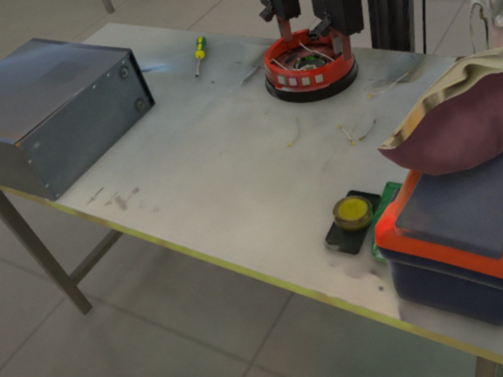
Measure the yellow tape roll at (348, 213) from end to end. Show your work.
Real size: about 7.0 cm
Edges: (333, 216), (372, 210)
Size in the image = sqrt((372 - 333)^2 + (216 - 210)^2) = 39 px
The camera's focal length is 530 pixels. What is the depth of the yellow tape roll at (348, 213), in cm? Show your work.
Distance from the camera = focal length * real size / size in the image = 530 * 7.0 / 39 = 95.1 cm
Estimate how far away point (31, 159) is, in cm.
109.6
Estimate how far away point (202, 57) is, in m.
1.514
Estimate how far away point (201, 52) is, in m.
1.507
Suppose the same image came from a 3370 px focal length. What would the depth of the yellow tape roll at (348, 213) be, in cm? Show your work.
Distance from the camera = focal length * real size / size in the image = 3370 * 7.0 / 39 = 604.9 cm
